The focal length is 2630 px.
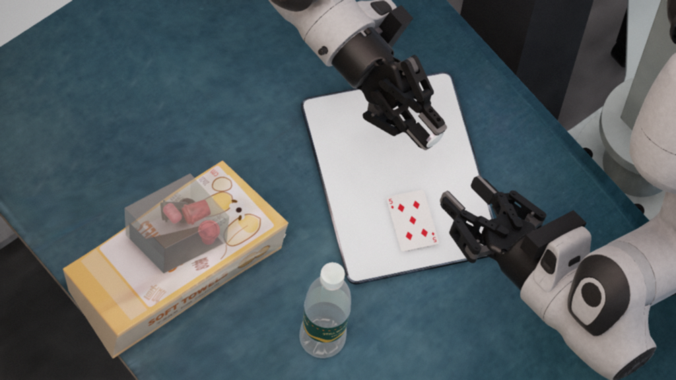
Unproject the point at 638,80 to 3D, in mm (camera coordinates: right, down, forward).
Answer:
(462, -169, 4032)

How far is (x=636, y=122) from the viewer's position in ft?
10.353

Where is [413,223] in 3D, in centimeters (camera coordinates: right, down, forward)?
(10.5, 4.7, 365.0)

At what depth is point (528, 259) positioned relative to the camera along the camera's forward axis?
3.396 meters

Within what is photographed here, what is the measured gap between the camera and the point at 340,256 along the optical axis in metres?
3.630

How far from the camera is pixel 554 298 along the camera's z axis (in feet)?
11.044

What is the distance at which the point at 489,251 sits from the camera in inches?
134.74

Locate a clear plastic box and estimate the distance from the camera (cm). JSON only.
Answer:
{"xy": [175, 219], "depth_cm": 346.6}

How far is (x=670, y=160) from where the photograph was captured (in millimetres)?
3121

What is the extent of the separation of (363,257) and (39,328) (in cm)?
89.1

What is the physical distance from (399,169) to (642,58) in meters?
0.503

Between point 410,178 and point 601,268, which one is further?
point 410,178

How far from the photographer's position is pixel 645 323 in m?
3.316

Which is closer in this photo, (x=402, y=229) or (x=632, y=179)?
(x=402, y=229)

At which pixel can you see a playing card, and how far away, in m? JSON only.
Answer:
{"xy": [411, 214], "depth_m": 3.656}

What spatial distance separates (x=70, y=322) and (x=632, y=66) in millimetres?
1029

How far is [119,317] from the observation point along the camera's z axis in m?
3.493

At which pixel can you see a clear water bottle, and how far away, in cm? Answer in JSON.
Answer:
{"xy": [325, 313], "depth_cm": 343.3}

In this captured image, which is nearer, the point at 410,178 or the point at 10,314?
the point at 410,178
